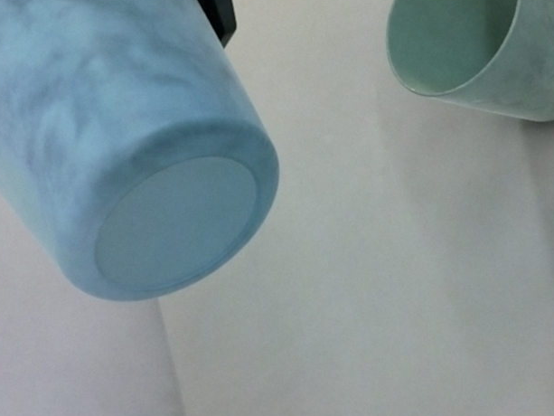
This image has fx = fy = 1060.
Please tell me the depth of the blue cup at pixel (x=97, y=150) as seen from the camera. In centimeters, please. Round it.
The blue cup at pixel (x=97, y=150) sits about 22 centimeters away.

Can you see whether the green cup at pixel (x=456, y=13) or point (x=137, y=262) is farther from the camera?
the green cup at pixel (x=456, y=13)

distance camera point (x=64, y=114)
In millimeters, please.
Its depth is about 229 millimeters.

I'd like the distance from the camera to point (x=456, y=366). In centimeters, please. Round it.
About 54 centimeters from the camera.

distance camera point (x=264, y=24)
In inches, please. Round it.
It's roughly 28 inches from the lens.

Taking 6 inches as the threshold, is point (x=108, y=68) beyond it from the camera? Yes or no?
yes

